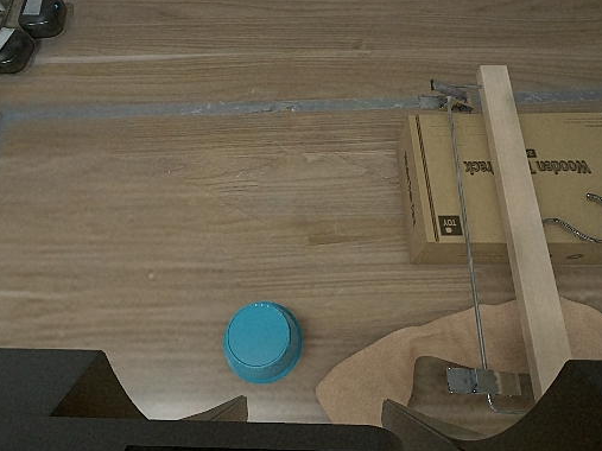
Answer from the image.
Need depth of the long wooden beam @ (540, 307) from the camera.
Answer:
Looks like 11.5 in.
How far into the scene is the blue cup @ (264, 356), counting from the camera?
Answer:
Looks like 12.2 in.
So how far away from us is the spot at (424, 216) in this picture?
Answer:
I'd say 13.3 in.
